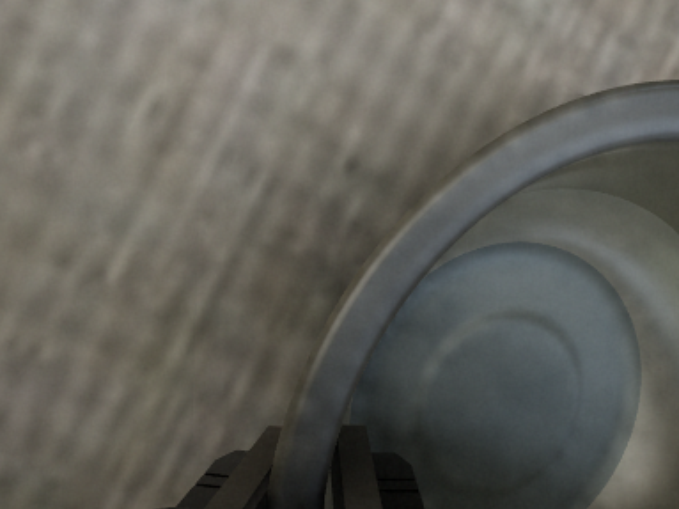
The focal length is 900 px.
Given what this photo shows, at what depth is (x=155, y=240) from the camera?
0.177 metres

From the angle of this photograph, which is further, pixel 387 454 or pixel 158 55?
pixel 158 55

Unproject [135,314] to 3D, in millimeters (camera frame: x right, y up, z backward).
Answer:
(-41, -12, -178)

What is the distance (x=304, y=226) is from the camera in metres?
0.188

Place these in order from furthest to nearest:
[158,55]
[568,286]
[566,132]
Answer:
[568,286]
[158,55]
[566,132]

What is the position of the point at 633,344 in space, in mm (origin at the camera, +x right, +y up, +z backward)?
(66, -20, -204)

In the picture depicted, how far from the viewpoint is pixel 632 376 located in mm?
206

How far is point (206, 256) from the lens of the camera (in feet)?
0.595

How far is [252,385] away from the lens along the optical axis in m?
0.190

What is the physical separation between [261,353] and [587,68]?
97 millimetres

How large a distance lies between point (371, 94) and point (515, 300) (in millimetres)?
53

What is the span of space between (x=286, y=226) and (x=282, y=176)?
10 millimetres

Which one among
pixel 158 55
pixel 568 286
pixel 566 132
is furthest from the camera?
pixel 568 286

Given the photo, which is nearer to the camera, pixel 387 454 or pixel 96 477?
pixel 387 454

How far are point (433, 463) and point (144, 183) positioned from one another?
0.083 meters

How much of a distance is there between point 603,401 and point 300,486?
101 mm

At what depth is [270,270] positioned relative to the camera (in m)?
0.187

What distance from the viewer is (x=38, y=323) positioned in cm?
17.2

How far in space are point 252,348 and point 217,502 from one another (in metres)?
0.068

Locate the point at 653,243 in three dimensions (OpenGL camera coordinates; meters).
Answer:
(0.065, 0.002, -0.190)

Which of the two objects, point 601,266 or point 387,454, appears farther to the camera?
point 601,266

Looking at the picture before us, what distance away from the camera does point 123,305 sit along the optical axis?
0.580 ft

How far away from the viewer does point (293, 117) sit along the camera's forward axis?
18.3 cm
